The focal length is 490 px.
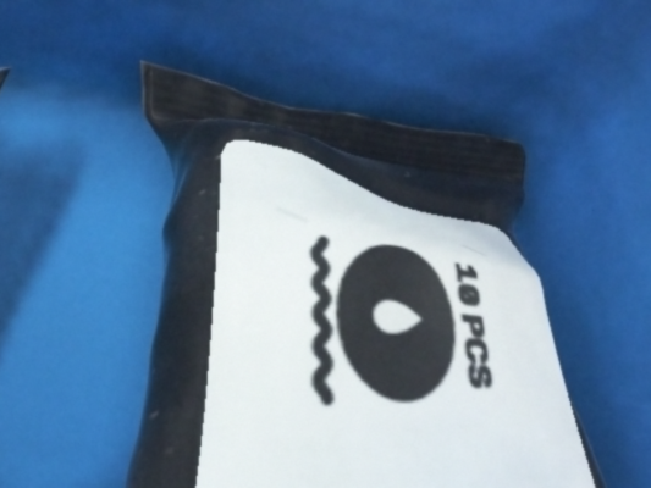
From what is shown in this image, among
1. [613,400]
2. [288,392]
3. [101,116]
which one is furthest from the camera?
[101,116]

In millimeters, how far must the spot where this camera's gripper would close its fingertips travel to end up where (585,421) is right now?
45

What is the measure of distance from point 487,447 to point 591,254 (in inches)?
2.10

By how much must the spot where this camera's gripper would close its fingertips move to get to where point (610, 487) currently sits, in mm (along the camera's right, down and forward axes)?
(40, 12, 16)

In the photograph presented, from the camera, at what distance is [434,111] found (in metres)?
0.12

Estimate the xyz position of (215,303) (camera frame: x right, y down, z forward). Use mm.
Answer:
(-15, 8, 67)

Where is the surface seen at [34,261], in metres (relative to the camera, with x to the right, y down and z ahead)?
(-0.059, 0.004, 0.101)

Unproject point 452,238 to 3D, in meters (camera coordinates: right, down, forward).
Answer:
(0.022, -0.001, 0.087)

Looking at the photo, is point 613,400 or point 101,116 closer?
point 613,400

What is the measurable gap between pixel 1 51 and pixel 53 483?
0.284 ft

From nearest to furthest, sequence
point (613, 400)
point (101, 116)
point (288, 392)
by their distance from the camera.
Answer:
point (288, 392), point (613, 400), point (101, 116)

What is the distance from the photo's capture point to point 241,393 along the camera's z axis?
0.06m

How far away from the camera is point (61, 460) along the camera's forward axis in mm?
93

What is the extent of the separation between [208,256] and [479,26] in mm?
68

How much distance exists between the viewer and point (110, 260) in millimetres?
105

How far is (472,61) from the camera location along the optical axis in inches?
4.02

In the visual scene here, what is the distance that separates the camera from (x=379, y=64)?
0.10m

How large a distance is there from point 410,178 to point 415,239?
2.8 centimetres

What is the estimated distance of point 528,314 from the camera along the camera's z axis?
8.0 cm

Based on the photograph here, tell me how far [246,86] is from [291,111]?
12 millimetres

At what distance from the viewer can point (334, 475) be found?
6.0 cm

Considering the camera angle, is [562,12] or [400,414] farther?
[562,12]

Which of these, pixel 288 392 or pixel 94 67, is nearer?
pixel 288 392

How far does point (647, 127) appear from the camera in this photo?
0.10m

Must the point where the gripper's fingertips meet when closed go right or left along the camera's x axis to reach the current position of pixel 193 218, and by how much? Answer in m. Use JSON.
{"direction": "left", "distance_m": 0.032}

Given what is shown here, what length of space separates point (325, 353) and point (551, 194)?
75 millimetres
